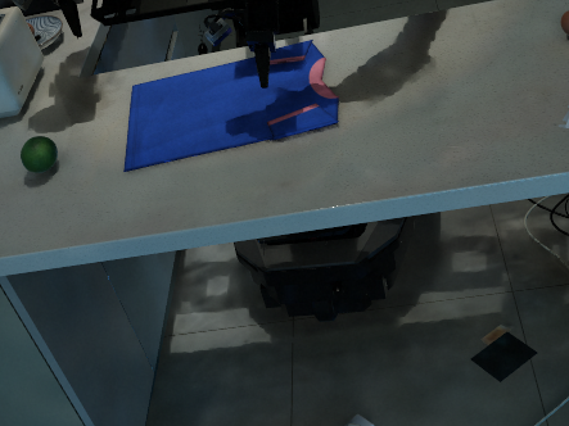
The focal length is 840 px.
Camera-to-point (465, 69) range?
Answer: 5.1 ft
depth from camera for the green lime at (43, 159)
Answer: 5.1 ft
In this picture, how far from the camera is point (428, 261)?
Answer: 7.9 ft
What's the range from the camera to point (437, 365)?
Answer: 6.9 ft
Am I right that point (184, 28) is closer to the camera than point (537, 393), or not? Reply YES or NO.
Answer: NO
Which of these is closer to the viewer: point (118, 196) or point (445, 327)?
Answer: point (118, 196)
Please give distance of point (428, 261) from the green lime at (43, 159).
Answer: 4.0 ft
